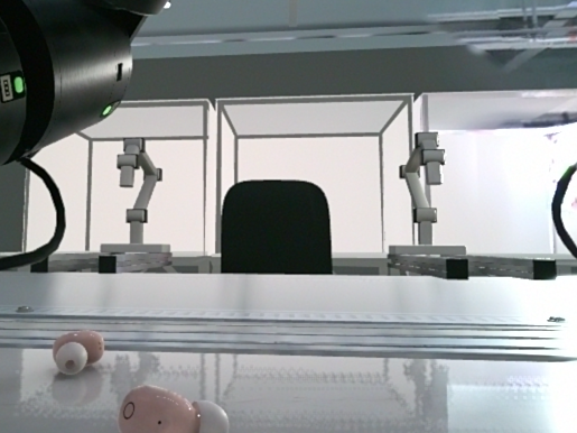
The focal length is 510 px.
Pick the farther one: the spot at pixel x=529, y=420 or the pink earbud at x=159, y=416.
spot at pixel x=529, y=420

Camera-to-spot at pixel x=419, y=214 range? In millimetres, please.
1125

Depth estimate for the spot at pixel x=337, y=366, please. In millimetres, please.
226

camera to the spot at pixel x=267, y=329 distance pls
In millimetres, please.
321

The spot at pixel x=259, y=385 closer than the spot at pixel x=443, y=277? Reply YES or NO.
YES

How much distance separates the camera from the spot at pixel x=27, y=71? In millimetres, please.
131

